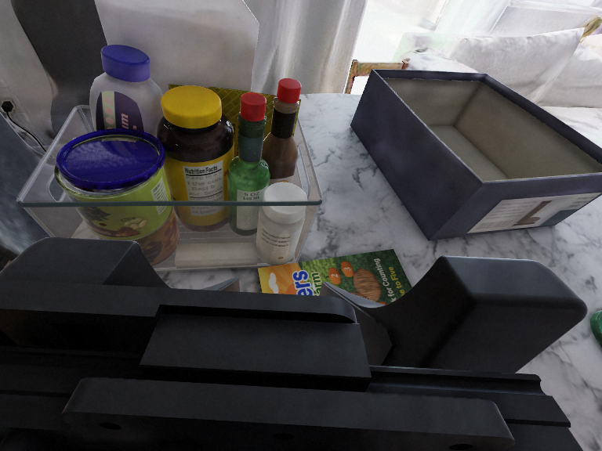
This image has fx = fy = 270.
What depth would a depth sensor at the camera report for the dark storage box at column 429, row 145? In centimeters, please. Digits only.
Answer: 40.4
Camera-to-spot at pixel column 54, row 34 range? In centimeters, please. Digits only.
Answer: 88.4
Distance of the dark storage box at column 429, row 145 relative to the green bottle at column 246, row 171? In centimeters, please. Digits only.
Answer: 27.2
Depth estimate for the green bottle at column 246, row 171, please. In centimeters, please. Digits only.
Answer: 28.1
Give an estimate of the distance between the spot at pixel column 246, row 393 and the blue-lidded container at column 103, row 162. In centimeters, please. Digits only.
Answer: 26.8
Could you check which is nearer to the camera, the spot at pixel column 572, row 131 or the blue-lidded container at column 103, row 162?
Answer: blue-lidded container at column 103, row 162
